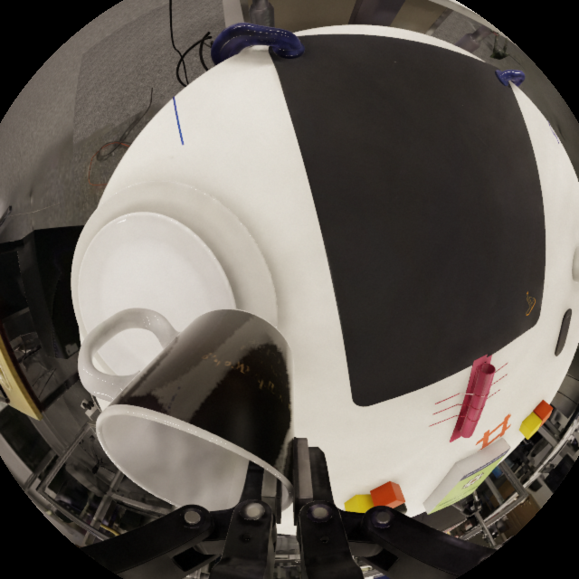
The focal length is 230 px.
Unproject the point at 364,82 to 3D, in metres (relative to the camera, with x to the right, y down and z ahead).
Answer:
(0.073, -0.202, 0.152)

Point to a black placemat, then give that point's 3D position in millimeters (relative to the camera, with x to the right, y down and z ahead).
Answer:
(393, 200), at (96, -82, 185)

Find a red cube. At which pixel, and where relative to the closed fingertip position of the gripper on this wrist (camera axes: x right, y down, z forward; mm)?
[384, 492], offset (187, 322, 208)

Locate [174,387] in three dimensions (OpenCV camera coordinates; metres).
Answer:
(-0.039, 0.033, 0.066)

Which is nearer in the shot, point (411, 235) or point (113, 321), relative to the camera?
point (113, 321)

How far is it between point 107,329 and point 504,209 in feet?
1.292

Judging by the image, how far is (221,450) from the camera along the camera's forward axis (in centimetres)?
12.0

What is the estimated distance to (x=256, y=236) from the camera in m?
0.195

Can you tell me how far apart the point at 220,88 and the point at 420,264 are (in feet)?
0.863

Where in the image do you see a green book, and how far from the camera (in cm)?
(454,482), 29.9 cm

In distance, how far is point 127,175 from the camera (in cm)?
17.4

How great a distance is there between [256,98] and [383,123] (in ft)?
0.396

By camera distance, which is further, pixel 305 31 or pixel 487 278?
pixel 487 278

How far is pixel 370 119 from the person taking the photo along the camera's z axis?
164 mm

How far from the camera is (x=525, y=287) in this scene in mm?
211

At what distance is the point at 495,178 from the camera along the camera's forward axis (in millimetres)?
174

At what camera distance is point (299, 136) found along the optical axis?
0.557ft

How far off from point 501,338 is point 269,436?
360mm

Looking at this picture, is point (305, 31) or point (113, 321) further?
point (305, 31)

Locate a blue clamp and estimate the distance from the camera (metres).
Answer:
[283, 49], 0.135 metres

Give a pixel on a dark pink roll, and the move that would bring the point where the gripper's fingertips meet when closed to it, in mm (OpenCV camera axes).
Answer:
(479, 367), offset (272, 36, 146)

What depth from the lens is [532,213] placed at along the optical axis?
0.597 feet
